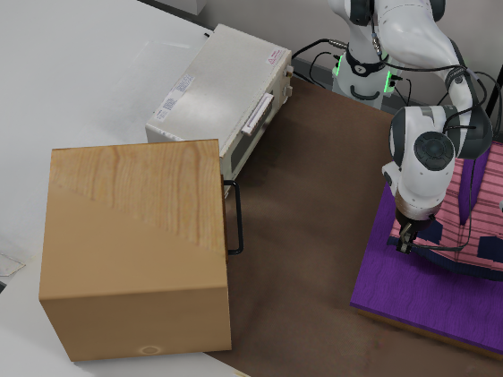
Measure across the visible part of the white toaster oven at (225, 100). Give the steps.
Actual size ≈ 26.6 cm
Endpoints: (182, 72), (267, 128)
Size in the image = sqrt((267 - 182)^2 + (128 - 72)^2) = 102 px
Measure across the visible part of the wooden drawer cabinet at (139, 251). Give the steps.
Actual size ≈ 45.0 cm
Endpoints: (133, 144), (146, 356)
Size in the image = sqrt((146 - 133)^2 + (356 - 144)^2) = 212 px
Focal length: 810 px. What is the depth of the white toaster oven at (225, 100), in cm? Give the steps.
Depth = focal length * actual size / size in the image = 810 * 26.6 / 102 = 211.2 cm
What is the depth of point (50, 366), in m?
1.73
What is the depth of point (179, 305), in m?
1.54
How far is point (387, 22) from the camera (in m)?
1.59
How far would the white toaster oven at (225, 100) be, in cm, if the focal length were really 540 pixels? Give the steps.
Depth = focal length * actual size / size in the image = 540 * 26.6 / 102 = 140.8 cm
